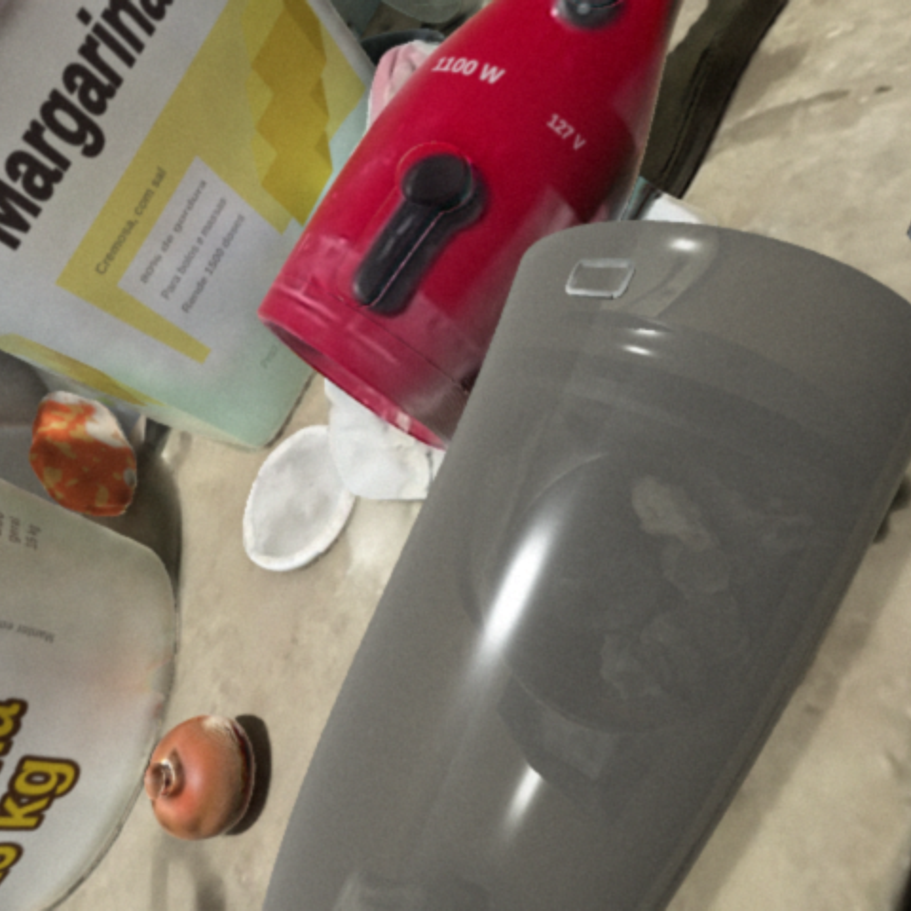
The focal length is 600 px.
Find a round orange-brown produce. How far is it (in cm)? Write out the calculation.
Location: (190, 790)
Edge pixels: (146, 777), (253, 777)
Span in pixels = 253 - 146 = 107 px
True span: about 4.7 cm
Distance = focal length * true span / span in pixels = 600 * 4.7 / 107 = 26.4 cm
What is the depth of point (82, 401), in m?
0.52
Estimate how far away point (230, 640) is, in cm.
33.7
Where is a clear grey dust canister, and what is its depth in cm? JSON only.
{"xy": [737, 496], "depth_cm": 11.5}
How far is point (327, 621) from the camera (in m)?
0.29
